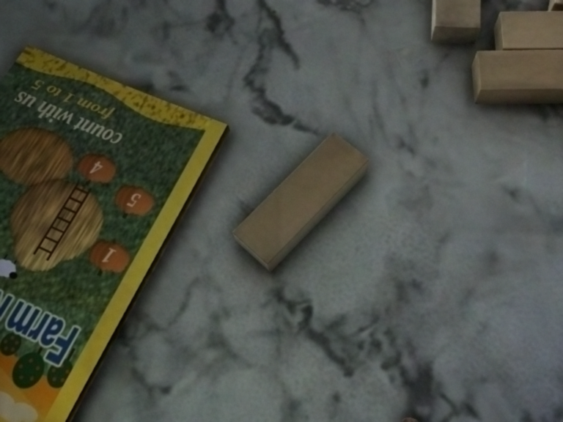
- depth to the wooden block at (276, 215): 302 millimetres
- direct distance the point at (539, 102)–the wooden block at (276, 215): 156 millimetres
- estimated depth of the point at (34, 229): 314 millimetres
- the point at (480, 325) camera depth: 289 millimetres
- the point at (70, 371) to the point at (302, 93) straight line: 190 millimetres
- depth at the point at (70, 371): 289 millimetres
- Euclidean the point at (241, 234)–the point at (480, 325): 123 millimetres
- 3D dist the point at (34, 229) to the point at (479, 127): 241 millimetres
